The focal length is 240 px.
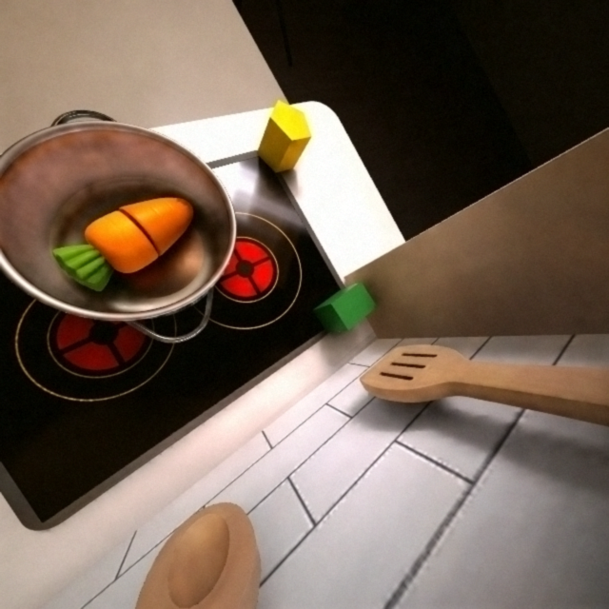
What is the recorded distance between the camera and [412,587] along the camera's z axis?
6.3cm

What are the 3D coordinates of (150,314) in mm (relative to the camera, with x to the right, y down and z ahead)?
(-87, 6, 133)

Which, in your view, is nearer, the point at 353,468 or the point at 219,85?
the point at 353,468

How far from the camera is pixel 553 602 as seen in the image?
0.164 ft

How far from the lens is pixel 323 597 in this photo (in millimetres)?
72

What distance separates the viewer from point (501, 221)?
0.387ft

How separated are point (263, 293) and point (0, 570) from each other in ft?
0.742

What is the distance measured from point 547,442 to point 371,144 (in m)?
1.295

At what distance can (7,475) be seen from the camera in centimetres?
13.9

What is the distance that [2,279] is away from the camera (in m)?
0.152

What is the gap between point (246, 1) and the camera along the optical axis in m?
0.957

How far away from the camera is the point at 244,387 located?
195 millimetres

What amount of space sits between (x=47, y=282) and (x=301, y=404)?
189 mm

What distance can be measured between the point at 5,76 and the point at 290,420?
0.499 meters

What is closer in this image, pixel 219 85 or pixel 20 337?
pixel 20 337

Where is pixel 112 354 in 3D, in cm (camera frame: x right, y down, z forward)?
(-13.6, 3.5, 16.7)

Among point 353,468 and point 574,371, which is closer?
point 574,371
